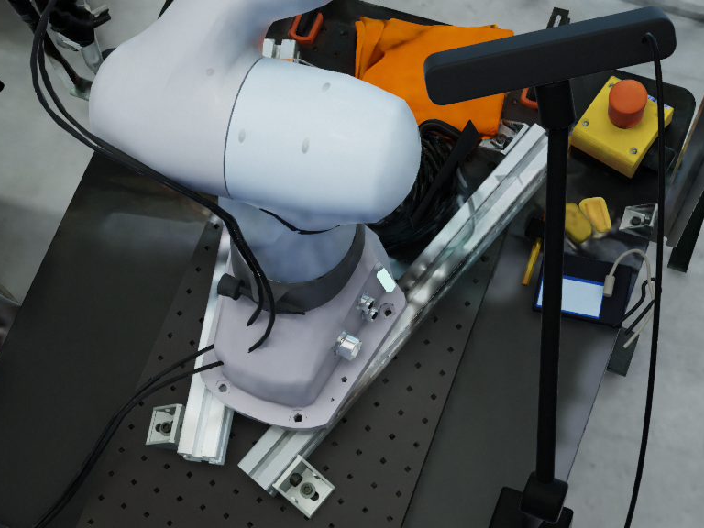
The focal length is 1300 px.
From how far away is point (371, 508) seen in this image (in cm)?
125.6

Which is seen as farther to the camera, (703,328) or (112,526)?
(703,328)

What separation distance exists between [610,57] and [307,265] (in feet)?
1.077

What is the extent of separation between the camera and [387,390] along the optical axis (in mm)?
1294

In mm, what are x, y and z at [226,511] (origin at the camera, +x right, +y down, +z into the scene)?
(-122, 243, 1273)

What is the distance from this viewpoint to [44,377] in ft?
4.459

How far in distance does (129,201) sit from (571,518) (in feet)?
1.893

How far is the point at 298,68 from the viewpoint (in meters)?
0.947

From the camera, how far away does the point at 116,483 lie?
129.8 centimetres

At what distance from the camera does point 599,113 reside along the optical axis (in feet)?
4.321

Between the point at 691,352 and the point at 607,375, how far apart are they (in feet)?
0.436

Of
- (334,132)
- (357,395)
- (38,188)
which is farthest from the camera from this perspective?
(38,188)

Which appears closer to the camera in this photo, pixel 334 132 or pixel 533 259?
pixel 334 132

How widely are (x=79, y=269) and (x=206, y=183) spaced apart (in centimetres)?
48.0

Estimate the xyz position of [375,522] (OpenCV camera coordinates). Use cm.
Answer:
(2.2, 24.8, 125.1)

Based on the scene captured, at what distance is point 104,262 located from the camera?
1394mm

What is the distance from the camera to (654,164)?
132.5 centimetres
